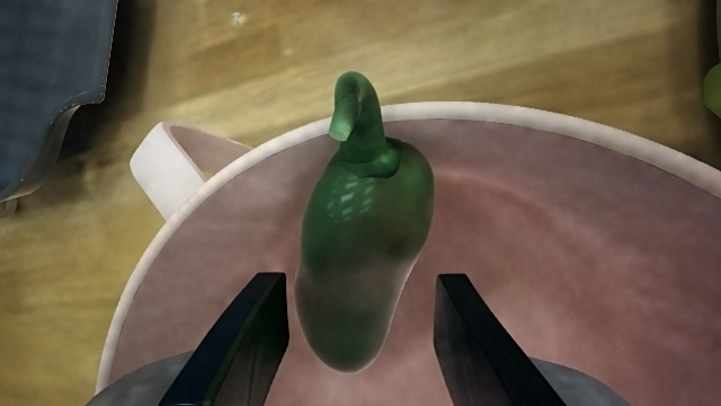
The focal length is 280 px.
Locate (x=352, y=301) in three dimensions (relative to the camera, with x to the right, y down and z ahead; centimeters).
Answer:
(-0.2, 2.5, 7.0)

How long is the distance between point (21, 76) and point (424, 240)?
248 mm

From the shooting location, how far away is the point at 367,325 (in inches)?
3.16

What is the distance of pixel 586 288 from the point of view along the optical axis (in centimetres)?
9.2

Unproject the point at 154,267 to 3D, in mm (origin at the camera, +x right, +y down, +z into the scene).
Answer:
(-41, 13, 56)

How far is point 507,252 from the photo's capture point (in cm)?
11.2

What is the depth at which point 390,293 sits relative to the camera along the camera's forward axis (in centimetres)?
7.3

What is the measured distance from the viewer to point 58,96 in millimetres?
157

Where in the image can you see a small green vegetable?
(362,240)

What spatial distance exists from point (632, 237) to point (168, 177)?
9.6 centimetres

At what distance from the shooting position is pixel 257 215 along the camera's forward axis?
7.1 cm

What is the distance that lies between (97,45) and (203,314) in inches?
6.68

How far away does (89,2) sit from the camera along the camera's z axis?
0.153 metres

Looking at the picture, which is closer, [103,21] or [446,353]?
[446,353]

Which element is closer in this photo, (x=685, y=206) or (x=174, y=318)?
(x=685, y=206)

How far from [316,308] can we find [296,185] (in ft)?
0.108

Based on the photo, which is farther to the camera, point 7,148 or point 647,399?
point 7,148

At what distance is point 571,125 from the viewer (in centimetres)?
3.5
